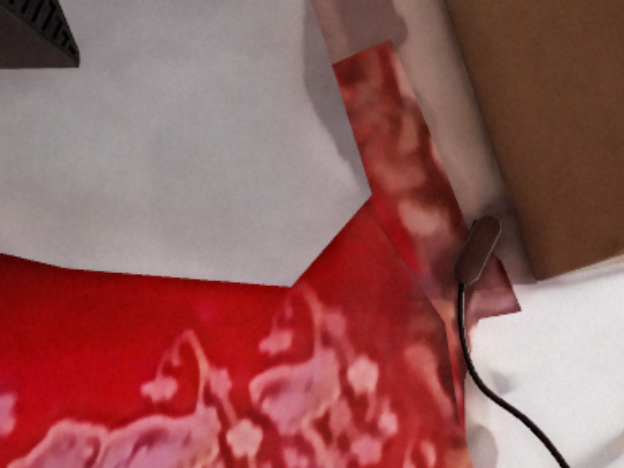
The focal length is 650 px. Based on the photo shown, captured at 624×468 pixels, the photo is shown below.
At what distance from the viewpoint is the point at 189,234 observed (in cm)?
27.5

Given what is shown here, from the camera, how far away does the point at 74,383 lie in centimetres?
26.5

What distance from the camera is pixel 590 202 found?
0.260 metres

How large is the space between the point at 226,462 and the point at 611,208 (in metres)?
0.181

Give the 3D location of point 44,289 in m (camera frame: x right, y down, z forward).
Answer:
(-0.112, 0.023, 0.272)

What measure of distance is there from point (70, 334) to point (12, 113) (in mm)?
99

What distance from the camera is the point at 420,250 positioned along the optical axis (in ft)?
1.002

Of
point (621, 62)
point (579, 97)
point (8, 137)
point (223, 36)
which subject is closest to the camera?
point (621, 62)

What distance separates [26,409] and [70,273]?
0.056 metres

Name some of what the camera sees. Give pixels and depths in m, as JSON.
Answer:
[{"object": "black cables", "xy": [470, 254], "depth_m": 0.299}]

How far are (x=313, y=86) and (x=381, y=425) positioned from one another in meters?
0.155

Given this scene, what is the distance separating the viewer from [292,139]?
11.62 inches

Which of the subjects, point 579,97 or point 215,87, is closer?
point 579,97

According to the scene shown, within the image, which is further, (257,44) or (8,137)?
(257,44)

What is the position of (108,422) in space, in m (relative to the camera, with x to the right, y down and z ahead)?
(-0.081, 0.075, 0.263)

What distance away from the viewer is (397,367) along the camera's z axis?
28.9 centimetres

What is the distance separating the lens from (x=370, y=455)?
27.8cm

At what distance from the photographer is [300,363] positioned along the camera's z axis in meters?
0.281
